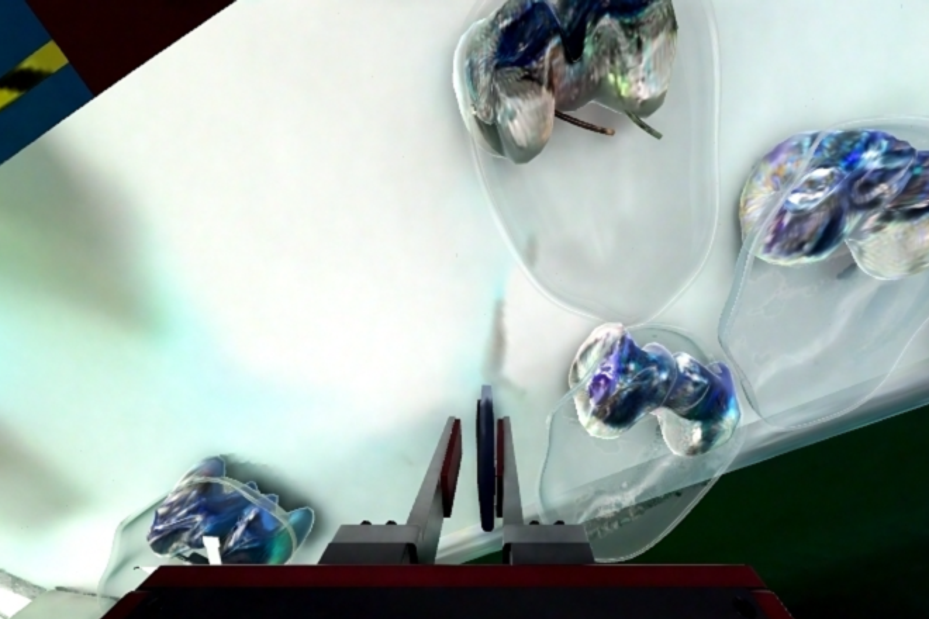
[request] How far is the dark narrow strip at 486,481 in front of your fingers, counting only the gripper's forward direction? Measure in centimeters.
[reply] 3.8 centimeters
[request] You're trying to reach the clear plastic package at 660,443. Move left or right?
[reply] Right
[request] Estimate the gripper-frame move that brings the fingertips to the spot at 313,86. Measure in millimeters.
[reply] 82 millimeters left; 174 millimeters up; 44 millimeters forward
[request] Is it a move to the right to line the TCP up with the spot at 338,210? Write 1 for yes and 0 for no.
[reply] 0
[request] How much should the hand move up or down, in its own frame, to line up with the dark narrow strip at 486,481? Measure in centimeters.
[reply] 6.7 centimeters down
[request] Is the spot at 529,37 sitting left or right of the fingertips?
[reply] Right
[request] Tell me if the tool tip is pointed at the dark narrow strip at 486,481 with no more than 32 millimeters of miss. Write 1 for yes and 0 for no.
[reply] 0
